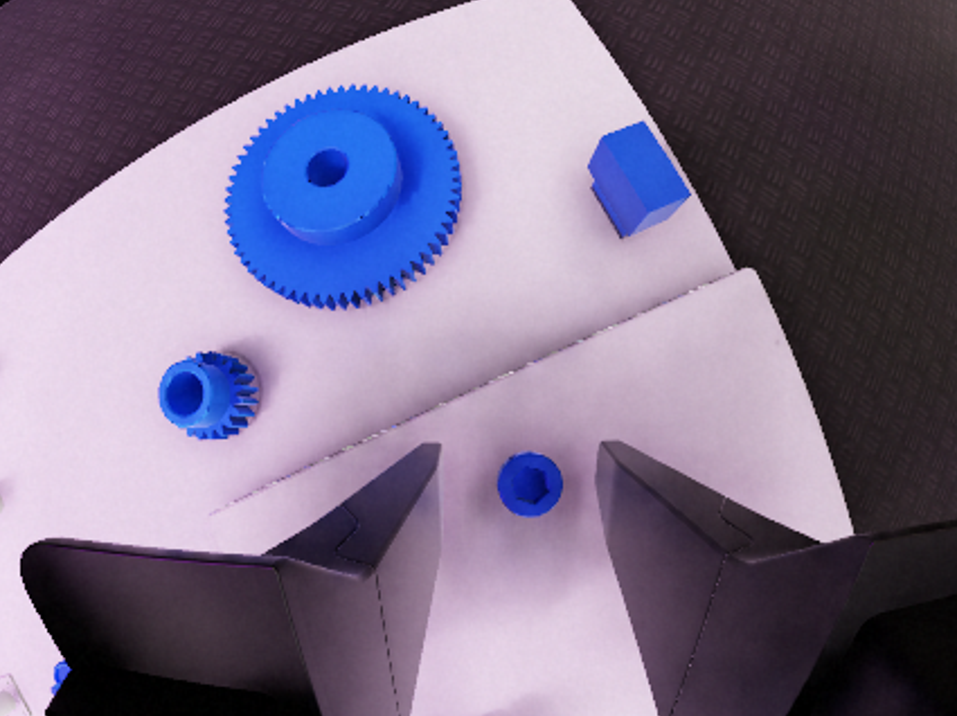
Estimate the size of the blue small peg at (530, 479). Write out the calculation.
True size: about 1.3 cm
Edges: (530, 450), (530, 517)
Size in the image = 517 - 450 = 67 px
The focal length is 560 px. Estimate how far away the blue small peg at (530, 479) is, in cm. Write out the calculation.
Distance = focal length * true size / size in the image = 560 * 1.3 / 67 = 10.9 cm
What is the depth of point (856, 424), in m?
0.144
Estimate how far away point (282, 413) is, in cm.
13.8
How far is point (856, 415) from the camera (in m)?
0.144
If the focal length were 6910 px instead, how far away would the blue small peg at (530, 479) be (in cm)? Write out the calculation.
Distance = focal length * true size / size in the image = 6910 * 1.3 / 67 = 134.1 cm
